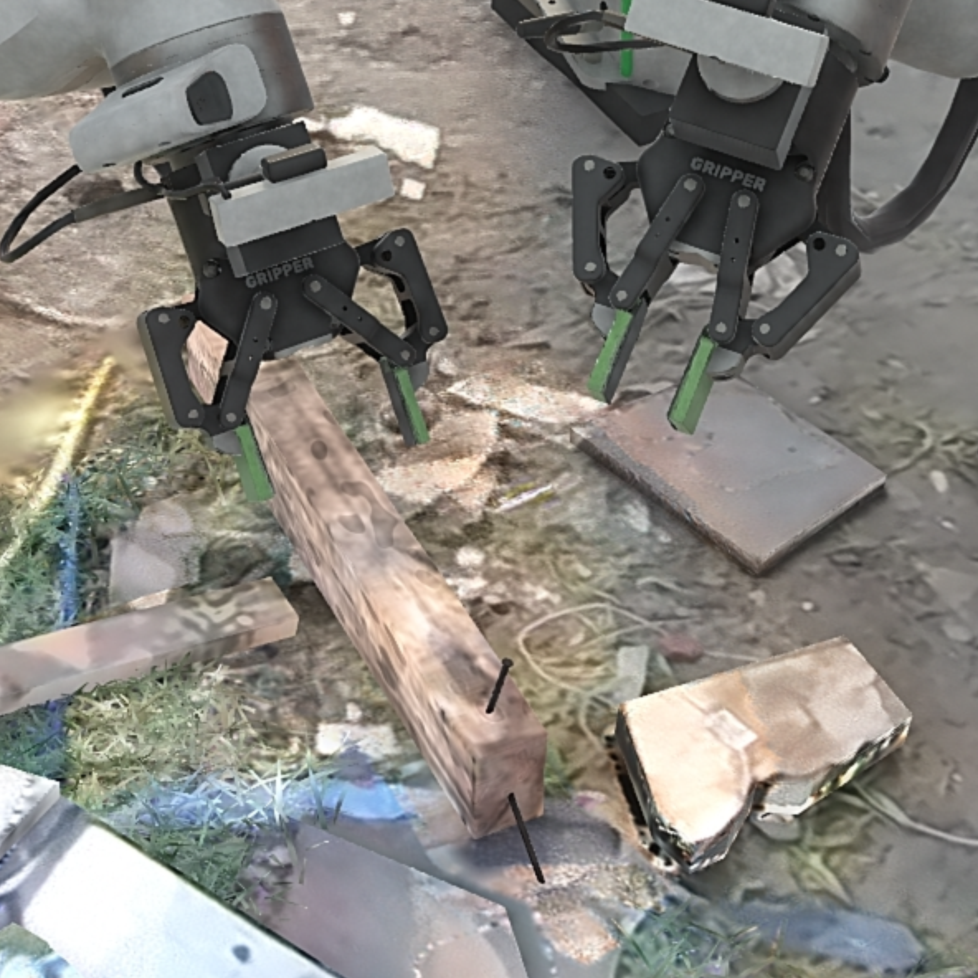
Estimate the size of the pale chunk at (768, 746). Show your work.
Actual size ≈ 14.1 cm
Edges: (636, 795), (898, 700)
Size in pixels = √((898 - 636)² + (795 - 700)²) = 279 px
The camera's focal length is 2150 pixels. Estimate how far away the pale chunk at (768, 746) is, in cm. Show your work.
Distance = focal length · actual size / size in pixels = 2150 · 14.1 / 279 = 108.7 cm
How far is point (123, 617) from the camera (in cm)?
105.6
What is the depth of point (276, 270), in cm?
104.6
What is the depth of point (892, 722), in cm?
103.6
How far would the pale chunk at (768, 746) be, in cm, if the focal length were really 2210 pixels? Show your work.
Distance = focal length · actual size / size in pixels = 2210 · 14.1 / 279 = 111.7 cm
